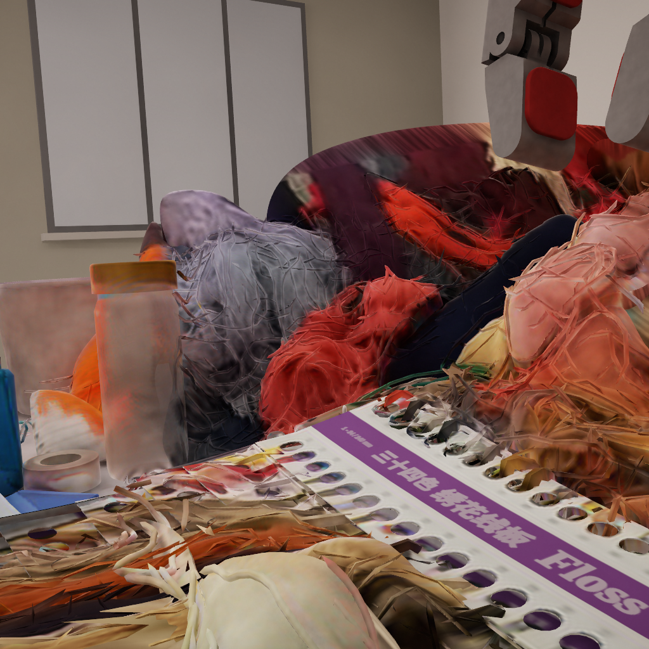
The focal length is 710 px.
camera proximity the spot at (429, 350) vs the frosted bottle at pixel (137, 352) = the frosted bottle at pixel (137, 352)
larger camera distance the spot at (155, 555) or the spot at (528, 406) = the spot at (528, 406)
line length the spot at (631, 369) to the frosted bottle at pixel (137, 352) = 29.5 centimeters
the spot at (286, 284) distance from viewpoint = 58.5 centimeters
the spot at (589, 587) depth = 21.5 centimeters
